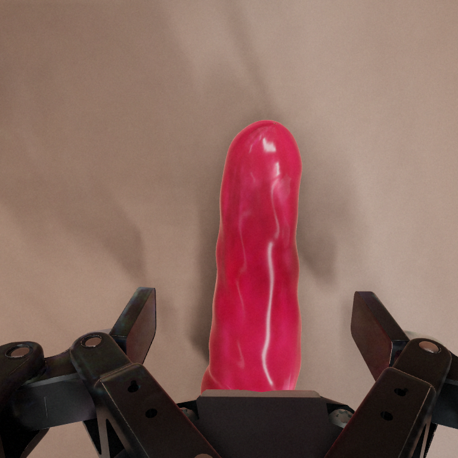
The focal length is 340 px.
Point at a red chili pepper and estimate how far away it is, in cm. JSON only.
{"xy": [271, 352], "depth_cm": 13.5}
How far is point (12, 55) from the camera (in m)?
0.139
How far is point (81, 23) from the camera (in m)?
0.136
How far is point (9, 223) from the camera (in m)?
0.161
